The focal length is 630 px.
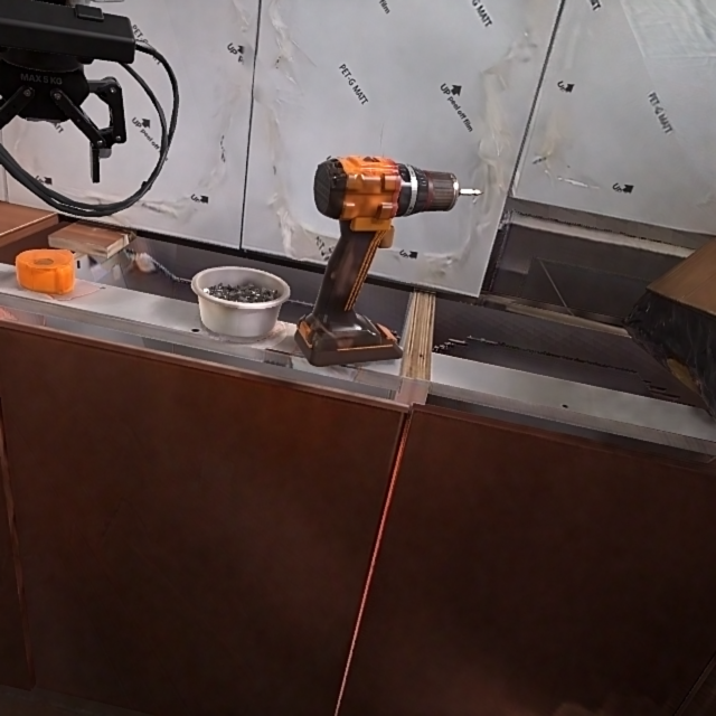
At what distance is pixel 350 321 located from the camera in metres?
0.708

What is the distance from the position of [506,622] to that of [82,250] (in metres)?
0.798

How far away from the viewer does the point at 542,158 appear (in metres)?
0.839

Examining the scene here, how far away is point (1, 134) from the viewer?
92.2 centimetres

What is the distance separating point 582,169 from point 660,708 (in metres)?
0.760

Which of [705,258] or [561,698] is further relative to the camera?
[561,698]

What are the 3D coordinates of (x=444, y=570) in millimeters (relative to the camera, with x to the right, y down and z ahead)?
(114, 278, 820)

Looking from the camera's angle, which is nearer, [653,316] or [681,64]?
[681,64]

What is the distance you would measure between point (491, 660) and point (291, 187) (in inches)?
28.80

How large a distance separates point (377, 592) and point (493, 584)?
157 mm

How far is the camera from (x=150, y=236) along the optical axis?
101.6 cm

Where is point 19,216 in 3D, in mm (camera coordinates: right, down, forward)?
(-499, -209, 922)

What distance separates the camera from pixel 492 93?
2.660ft

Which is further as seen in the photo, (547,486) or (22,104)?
(547,486)

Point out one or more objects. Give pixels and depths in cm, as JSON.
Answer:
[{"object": "black wrapped block", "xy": [665, 323], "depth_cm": 82.3}, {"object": "wooden offcut", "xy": [104, 241], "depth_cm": 92.9}, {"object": "orange tape measure", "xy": [45, 272], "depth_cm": 73.6}]

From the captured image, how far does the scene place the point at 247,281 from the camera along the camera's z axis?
2.612 ft

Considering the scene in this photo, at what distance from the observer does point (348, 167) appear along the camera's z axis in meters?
0.615

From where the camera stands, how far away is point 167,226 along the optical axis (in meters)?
0.951
